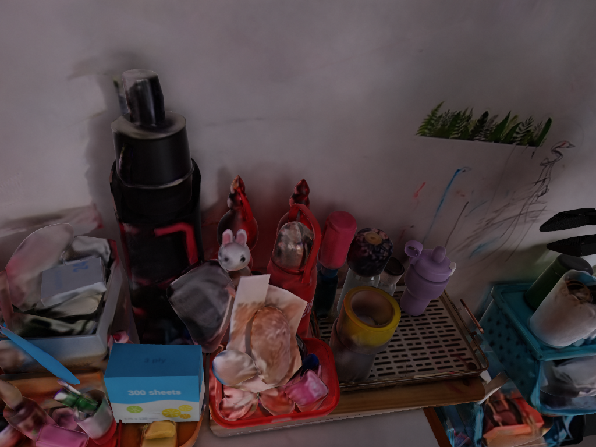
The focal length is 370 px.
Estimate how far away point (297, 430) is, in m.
0.675
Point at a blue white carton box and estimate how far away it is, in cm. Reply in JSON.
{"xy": [149, 393], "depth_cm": 55.8}
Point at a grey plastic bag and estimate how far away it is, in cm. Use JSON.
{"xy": [210, 316], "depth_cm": 55.3}
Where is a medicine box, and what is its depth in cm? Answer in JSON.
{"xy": [78, 286], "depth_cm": 53.9}
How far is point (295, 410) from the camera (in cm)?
63.9
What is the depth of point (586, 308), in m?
0.786
